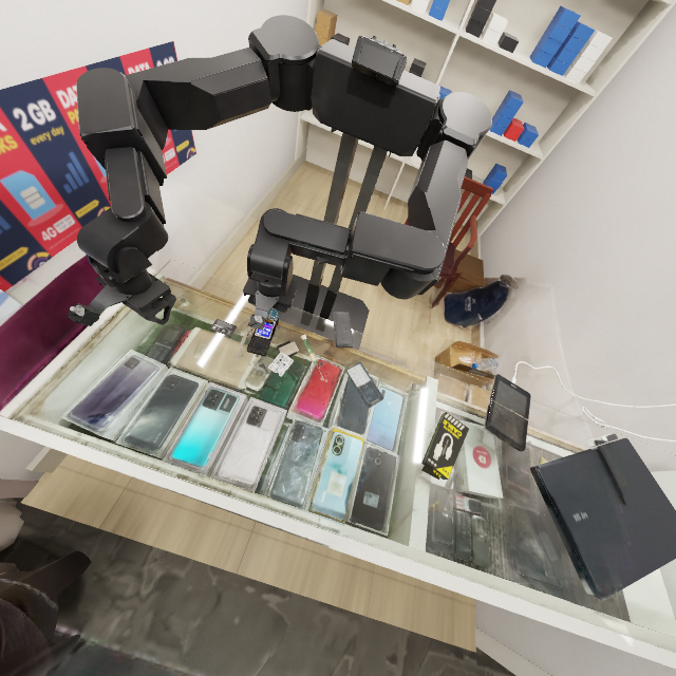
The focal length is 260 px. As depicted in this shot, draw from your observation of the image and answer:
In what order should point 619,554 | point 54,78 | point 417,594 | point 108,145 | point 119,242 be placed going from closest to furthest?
point 119,242 → point 108,145 → point 619,554 → point 54,78 → point 417,594

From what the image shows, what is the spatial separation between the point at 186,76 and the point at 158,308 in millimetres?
442

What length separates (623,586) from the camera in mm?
545

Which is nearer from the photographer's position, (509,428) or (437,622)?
(509,428)

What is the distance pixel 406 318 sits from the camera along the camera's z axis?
2.080m

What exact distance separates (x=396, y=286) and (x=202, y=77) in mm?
542

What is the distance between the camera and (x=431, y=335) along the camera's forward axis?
2.054 meters

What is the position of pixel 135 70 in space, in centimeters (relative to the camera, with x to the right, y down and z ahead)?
(-68.5, -90.7, 88.7)

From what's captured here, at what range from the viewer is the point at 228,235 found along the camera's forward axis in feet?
6.275

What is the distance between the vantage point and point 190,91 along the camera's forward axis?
504mm

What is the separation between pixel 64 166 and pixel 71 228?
0.186m

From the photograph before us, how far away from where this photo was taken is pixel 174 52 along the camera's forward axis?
0.998 meters

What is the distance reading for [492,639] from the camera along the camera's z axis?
3.685ft

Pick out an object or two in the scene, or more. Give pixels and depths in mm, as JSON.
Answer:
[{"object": "dark grey slab", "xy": [344, 338], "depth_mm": 712}, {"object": "black tablet", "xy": [509, 401], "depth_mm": 735}, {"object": "navy blue bag", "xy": [494, 296], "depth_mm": 1981}]

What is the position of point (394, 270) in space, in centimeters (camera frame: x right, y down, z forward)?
(10.2, -12.2, 47.5)

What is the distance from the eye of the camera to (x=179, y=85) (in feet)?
1.619

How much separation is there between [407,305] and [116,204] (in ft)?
6.493

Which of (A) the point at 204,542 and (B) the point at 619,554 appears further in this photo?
(A) the point at 204,542
